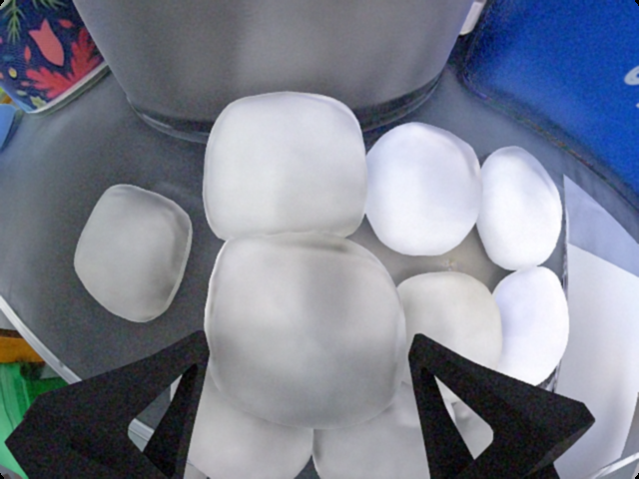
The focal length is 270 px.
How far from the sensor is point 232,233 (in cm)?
12.7

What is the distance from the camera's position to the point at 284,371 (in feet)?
0.336

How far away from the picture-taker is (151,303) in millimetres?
147

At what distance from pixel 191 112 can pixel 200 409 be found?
0.608 feet

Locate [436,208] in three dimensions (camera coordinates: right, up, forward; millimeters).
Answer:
(72, 19, 156)

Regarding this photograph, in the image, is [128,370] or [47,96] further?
[47,96]

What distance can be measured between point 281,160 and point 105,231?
0.422ft

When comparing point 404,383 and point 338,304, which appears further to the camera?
point 404,383

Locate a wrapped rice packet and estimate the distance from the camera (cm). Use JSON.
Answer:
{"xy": [301, 290], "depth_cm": 11.2}

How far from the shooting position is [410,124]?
18.0 centimetres

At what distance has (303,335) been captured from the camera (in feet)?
0.349

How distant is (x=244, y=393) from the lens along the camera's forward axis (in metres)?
0.102

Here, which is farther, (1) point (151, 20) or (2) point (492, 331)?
(2) point (492, 331)

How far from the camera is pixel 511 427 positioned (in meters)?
0.042

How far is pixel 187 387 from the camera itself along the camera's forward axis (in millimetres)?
86

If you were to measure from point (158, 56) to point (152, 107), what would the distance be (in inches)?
2.54

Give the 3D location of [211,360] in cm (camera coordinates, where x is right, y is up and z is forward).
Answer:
(-5.0, -5.6, 11.0)

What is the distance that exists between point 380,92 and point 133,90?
0.185 m
